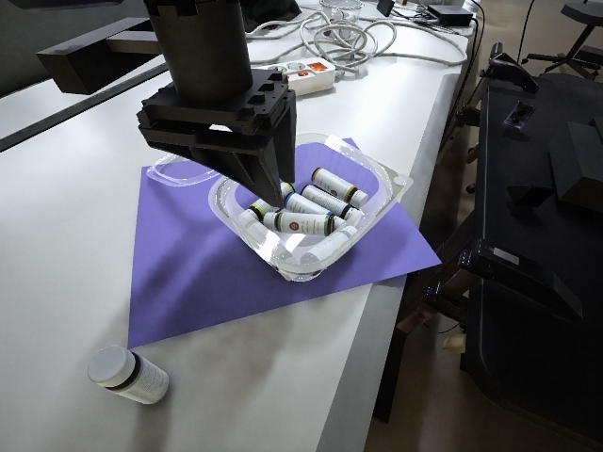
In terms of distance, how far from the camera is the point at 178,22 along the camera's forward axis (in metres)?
0.16

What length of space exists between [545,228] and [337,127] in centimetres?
33.1

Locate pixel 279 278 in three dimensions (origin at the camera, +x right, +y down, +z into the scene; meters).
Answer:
(-0.023, 0.055, 0.291)

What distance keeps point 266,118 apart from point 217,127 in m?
0.32

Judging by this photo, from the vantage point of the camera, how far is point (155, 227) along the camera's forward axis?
32.9cm

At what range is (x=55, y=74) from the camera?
0.19 m

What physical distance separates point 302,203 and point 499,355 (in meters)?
0.24

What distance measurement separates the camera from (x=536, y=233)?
1.073ft

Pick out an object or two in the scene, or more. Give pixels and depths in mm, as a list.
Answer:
- olive banded bottle [315,227]: 294 mm
- black box [445,13]: 889 mm
- power strip cable [345,56]: 672 mm
- white bottle [344,194]: 349 mm

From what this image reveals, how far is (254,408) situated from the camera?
0.22m

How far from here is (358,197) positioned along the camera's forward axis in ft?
1.12

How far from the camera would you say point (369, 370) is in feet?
0.81

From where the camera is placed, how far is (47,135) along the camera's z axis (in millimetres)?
442

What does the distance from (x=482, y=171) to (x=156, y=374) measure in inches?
18.11

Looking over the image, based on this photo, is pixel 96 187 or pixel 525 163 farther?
pixel 525 163

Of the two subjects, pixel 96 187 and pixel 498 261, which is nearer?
pixel 498 261

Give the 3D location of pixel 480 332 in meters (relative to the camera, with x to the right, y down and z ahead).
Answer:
(0.163, 0.097, 0.251)

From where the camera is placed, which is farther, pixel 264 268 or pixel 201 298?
pixel 264 268
